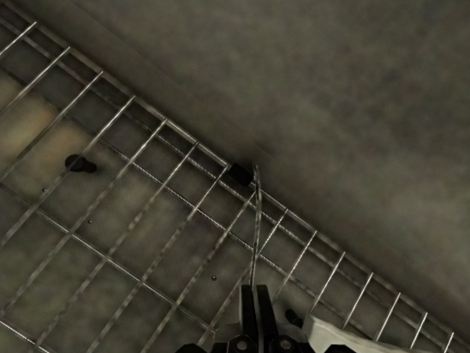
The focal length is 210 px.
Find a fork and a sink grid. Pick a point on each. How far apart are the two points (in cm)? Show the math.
Fork: at (256, 182), depth ≈ 12.0 cm
Sink grid: at (246, 180), depth ≈ 15.1 cm
Gap across the image ≈ 0.4 cm
Depth gap = 15.1 − 12.0 = 3.1 cm
Total distance = √(gap across the image² + depth gap²) = √(0.4² + 3.1²) = 3.1 cm
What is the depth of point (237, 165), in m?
0.15
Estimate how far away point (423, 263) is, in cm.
13.5
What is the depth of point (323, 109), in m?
0.08
